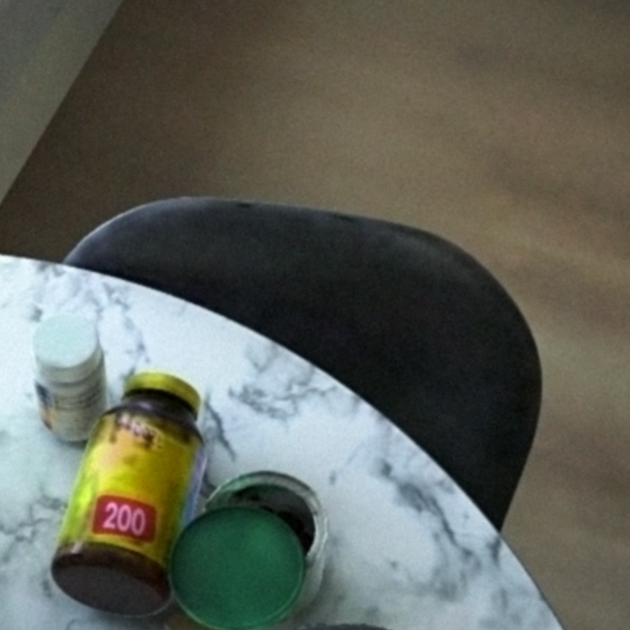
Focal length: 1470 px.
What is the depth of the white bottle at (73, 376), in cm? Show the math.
True size ~ 5.0 cm
Endpoints: (34, 383), (105, 371)
Size in pixels = sqrt((105 - 34)**2 + (383 - 371)**2) = 72 px
Depth = focal length * true size / size in pixels = 1470 * 5.0 / 72 = 102.1 cm
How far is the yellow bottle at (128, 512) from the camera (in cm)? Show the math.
True size ~ 15.5 cm
Endpoints: (103, 612), (160, 391)
Size in pixels = sqrt((160 - 103)**2 + (612 - 391)**2) = 228 px
Depth = focal length * true size / size in pixels = 1470 * 15.5 / 228 = 99.9 cm
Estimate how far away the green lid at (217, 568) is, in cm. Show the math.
True size ~ 8.9 cm
Endpoints: (167, 568), (306, 568)
Size in pixels = 306 - 167 = 139 px
Depth = focal length * true size / size in pixels = 1470 * 8.9 / 139 = 94.1 cm
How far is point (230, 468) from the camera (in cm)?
106.6
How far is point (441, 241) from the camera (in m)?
1.13
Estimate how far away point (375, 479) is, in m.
1.06
